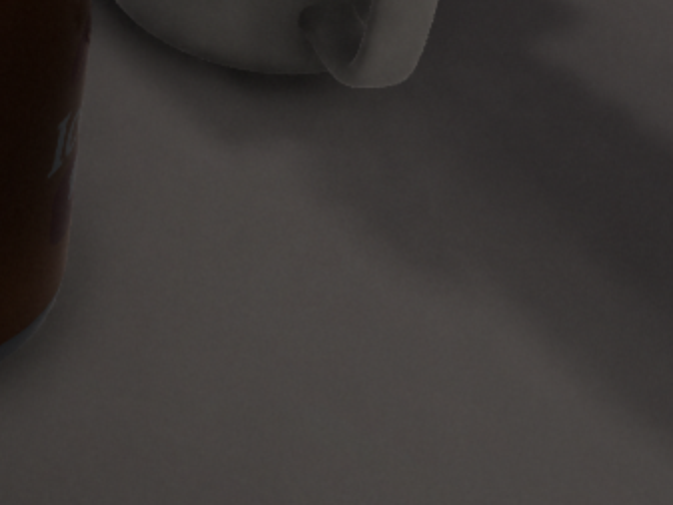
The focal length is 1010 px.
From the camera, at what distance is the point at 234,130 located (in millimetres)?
248

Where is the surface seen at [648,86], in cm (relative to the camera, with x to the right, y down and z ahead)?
(8.3, -4.7, 30.4)

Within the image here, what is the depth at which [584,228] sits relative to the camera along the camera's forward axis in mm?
256

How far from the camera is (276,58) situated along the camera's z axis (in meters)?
0.258

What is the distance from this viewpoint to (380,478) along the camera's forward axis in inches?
7.63

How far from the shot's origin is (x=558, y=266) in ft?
0.803

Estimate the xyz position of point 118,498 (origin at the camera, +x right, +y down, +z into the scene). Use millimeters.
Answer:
(-38, 43, 175)

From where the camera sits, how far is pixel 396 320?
22.1cm

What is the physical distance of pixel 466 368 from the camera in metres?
0.217

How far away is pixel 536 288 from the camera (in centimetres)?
23.8

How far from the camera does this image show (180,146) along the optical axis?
23.9 cm
